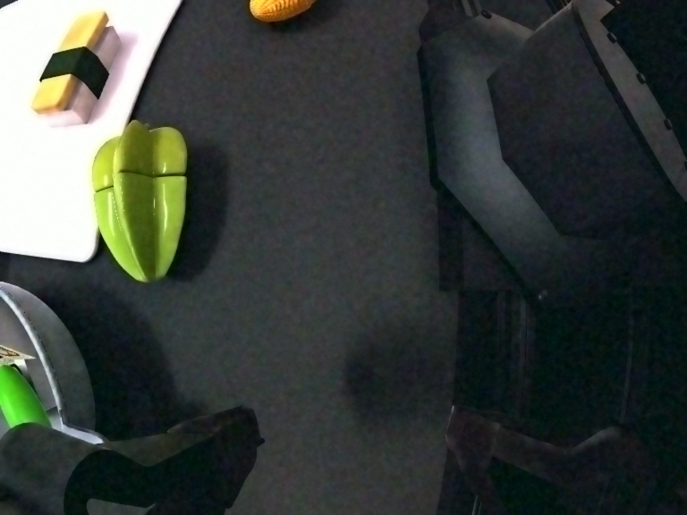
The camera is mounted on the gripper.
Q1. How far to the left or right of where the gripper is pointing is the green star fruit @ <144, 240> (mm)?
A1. 91 mm left, approximately.

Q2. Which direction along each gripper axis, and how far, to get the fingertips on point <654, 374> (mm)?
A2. It's 282 mm right, 40 mm down and 92 mm forward in the gripper's frame.

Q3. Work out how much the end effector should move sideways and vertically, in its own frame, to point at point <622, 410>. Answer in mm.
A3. The alignment correction needed for point <622, 410> in the gripper's frame is 248 mm right and 70 mm down.

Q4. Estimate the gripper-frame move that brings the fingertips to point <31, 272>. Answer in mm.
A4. In the gripper's frame, the offset from the fingertips to point <31, 272> is 199 mm left, 53 mm up and 33 mm forward.

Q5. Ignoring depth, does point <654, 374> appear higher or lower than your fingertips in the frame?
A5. Point <654, 374> is higher in the frame.

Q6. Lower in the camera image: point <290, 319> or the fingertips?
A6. The fingertips are lower in the camera image.

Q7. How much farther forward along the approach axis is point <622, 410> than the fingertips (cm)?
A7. About 10.2 cm along the axis.

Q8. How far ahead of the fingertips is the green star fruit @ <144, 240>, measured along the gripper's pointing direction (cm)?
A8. 1.9 cm.

